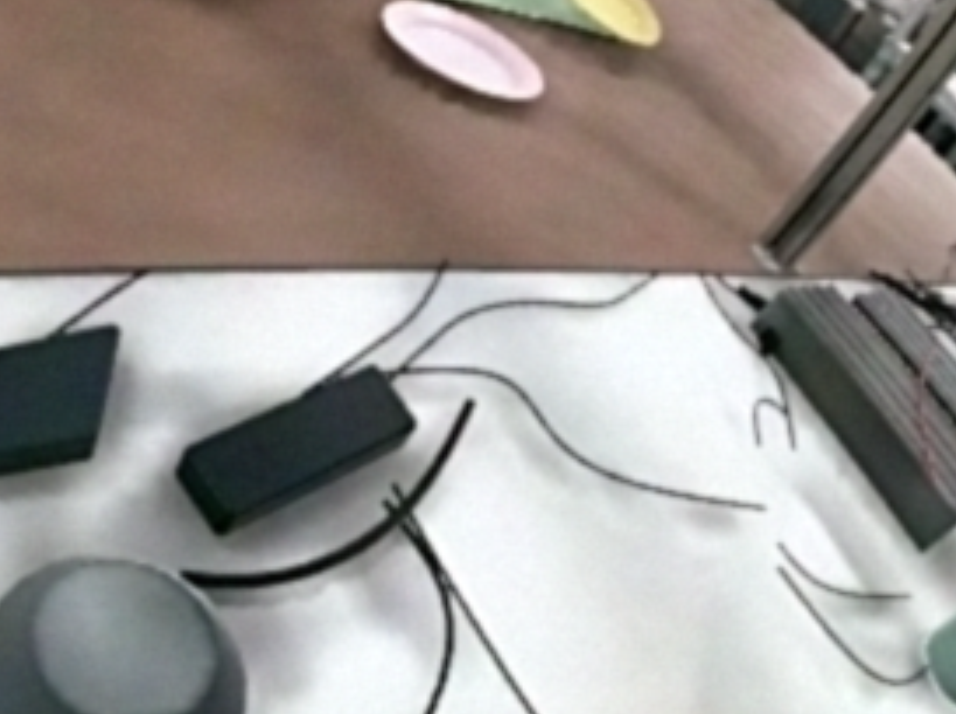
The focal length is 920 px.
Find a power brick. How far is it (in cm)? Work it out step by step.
Position in the image: (327, 421)
Endpoints: (275, 406), (316, 489)
Apparent size = sqrt((316 - 275)**2 + (489 - 406)**2) = 93 px
Physical size ~ 5.0 cm
Distance = focal length * physical size / apparent size = 920 * 5.0 / 93 = 49.5 cm
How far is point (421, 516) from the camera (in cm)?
51.1
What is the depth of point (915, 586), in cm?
66.5
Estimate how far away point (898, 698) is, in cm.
56.6
